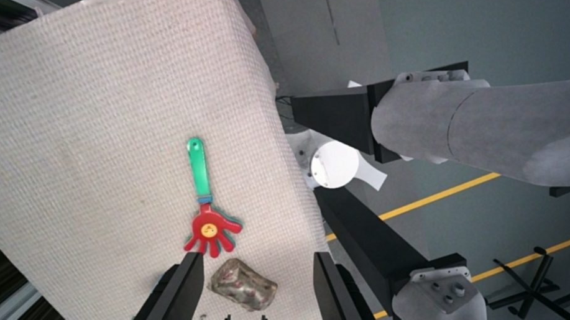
Question: What's the physical length of the shiny spotted packet at (239, 282)?
Answer: about 148 mm

